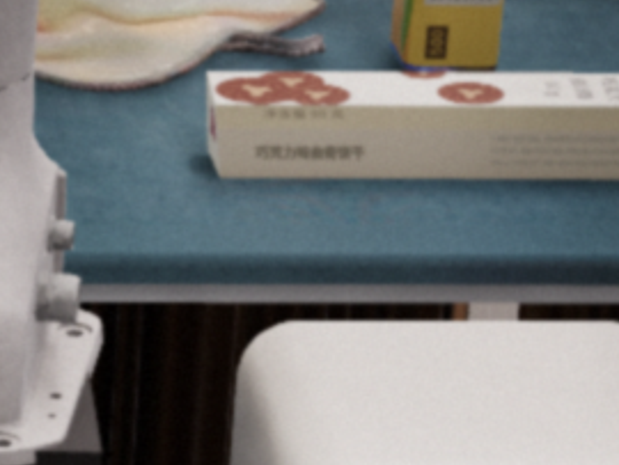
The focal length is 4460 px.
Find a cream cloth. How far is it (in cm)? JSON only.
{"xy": [76, 37], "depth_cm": 254.9}
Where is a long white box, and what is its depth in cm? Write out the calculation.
Position in the image: (569, 111)
Endpoints: (461, 178), (462, 73)
Span in the image = √((462 − 461)² + (178 − 73)²) = 105 px
Actual span ≈ 5.8 cm
Distance = focal length × actual span / span in the image = 4460 × 5.8 / 105 = 246.4 cm
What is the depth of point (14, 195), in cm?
204.3
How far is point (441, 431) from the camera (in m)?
2.012
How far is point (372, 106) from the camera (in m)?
2.368
